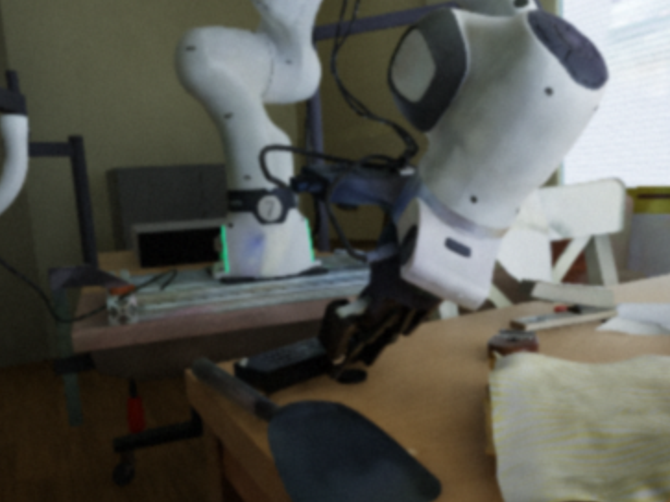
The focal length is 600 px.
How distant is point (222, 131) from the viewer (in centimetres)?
95.6

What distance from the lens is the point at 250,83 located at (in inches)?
36.21

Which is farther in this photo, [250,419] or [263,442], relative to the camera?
[250,419]

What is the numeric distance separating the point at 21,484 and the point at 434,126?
211.9 centimetres

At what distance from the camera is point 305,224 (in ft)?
3.354

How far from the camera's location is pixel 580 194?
1.034 metres

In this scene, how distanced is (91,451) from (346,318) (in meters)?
2.094

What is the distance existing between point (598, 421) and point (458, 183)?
0.599ft

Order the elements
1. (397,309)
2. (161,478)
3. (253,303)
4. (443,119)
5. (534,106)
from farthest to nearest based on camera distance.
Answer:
(161,478) → (253,303) → (397,309) → (443,119) → (534,106)

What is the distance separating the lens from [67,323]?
2.881 ft

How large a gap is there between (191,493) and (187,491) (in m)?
0.020

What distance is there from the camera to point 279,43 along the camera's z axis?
37.04 inches

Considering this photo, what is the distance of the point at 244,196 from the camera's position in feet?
3.131

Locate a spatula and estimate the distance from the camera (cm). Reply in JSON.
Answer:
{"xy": [320, 467], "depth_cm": 37.2}

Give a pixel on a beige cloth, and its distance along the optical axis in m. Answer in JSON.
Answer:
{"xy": [591, 447], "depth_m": 0.343}

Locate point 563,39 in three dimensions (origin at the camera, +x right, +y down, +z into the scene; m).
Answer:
(0.146, -0.135, 0.384)

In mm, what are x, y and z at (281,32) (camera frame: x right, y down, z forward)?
(-80, -329, 919)

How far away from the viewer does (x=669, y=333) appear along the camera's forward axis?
2.221ft

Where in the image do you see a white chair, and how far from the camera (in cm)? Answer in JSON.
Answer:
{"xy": [591, 227], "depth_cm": 102.6}

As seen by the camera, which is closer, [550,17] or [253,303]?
[550,17]
